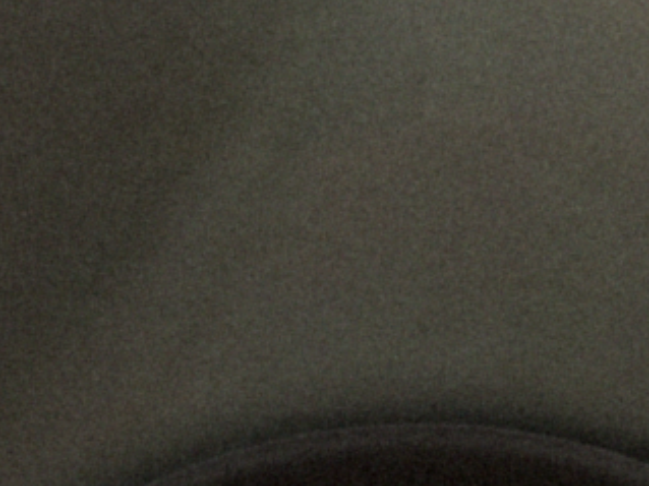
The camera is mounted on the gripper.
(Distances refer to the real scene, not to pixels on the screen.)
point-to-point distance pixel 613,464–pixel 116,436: 2.8 cm.
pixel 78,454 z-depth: 9.4 cm.
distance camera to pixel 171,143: 9.2 cm.
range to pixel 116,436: 9.4 cm.
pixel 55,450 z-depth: 9.4 cm.
